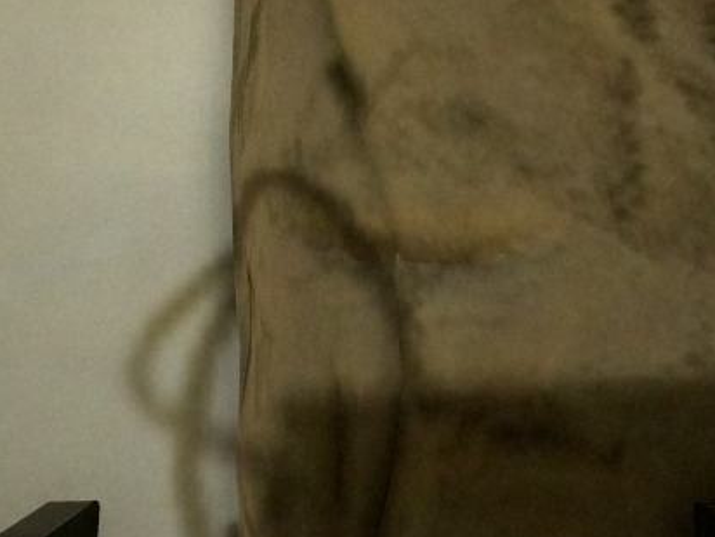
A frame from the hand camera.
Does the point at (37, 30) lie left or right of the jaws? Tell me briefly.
Left!
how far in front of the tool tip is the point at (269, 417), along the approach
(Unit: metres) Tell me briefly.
0.012 meters forward.
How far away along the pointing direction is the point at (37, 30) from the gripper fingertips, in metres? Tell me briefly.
Around 0.036 meters to go.
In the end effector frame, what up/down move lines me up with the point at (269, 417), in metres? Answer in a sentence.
Offset is 0.016 meters up.
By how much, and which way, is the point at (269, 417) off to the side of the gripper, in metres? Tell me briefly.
Best guess: 0.023 meters left.
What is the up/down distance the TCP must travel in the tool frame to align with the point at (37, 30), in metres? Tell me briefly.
Target offset 0.104 meters up.
